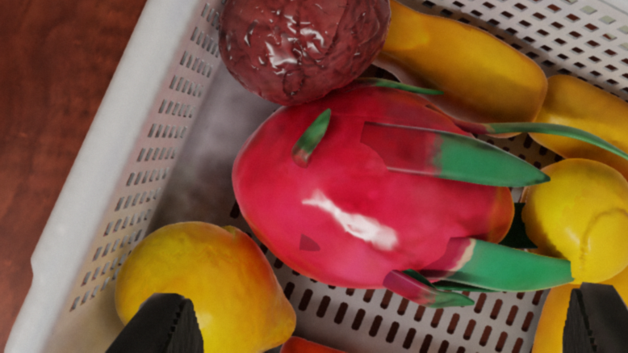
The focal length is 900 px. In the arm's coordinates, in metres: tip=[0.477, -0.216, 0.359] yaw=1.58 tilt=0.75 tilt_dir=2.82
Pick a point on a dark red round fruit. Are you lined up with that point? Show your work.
Dark red round fruit: at (293, 4)
Spot straight below the gripper: (202, 128)
Error right in the picture ≈ 0.032 m
Error up in the picture ≈ 0.056 m
Picture right, in the arm's axes = (cos(yaw), sin(yaw)) = (cos(1.58), sin(1.58)) = (-0.009, 1.000)
Picture up, in the arm's axes = (-sin(yaw), cos(yaw)) = (-1.000, -0.009)
Move = error right × picture right + error up × picture up = 0.032 × (-0.009, 1.000) + 0.056 × (-1.000, -0.009) = (-0.056, 0.031) m
Target = tip + move = (0.477, -0.216) + (-0.056, 0.031) = (0.421, -0.185) m
Distance to move = √((-0.056)² + 0.031²) = 0.064 m
Lined up (within 0.02 m)? 0.064 ≥ 0.02, so no
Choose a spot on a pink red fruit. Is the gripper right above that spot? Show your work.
Pink red fruit: at (426, 229)
Spot straight below the gripper: (202, 128)
Error right in the picture ≈ 0.086 m
Error up in the picture ≈ -0.038 m
Picture right, in the arm's axes = (cos(yaw), sin(yaw)) = (cos(1.58), sin(1.58)) = (-0.009, 1.000)
Picture up, in the arm's axes = (-sin(yaw), cos(yaw)) = (-1.000, -0.009)
Move = error right × picture right + error up × picture up = 0.086 × (-0.009, 1.000) + (-0.038) × (-1.000, -0.009) = (0.037, 0.086) m
Target = tip + move = (0.477, -0.216) + (0.037, 0.086) = (0.514, -0.130) m
Distance to move = √(0.037² + 0.086²) = 0.094 m
Lined up (within 0.02 m)? 0.094 ≥ 0.02, so no
